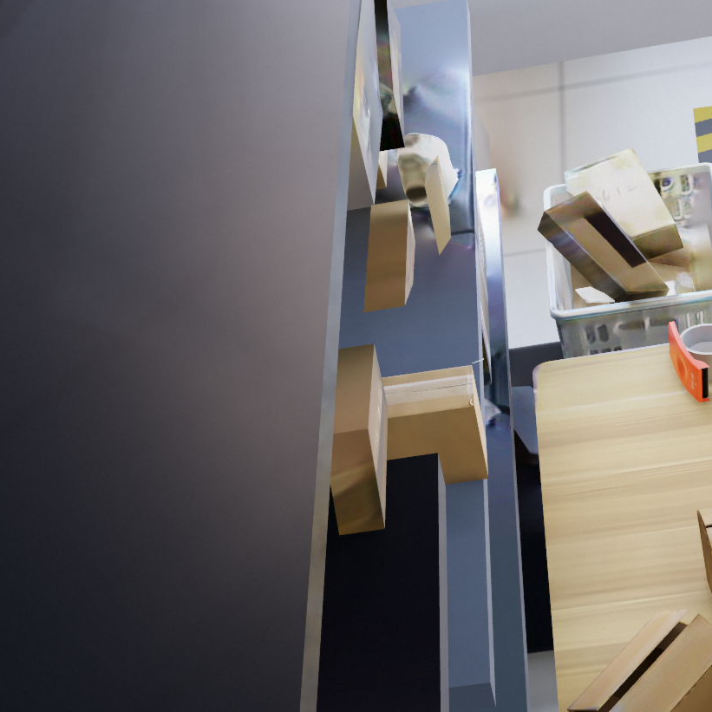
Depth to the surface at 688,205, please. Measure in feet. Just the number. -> 12.8
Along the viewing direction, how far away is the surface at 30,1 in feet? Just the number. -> 7.5
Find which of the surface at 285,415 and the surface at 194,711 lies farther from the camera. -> surface at 285,415
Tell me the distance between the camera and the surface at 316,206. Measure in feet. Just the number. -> 5.8
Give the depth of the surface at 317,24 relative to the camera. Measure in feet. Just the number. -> 6.8
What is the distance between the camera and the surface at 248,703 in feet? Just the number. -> 4.1
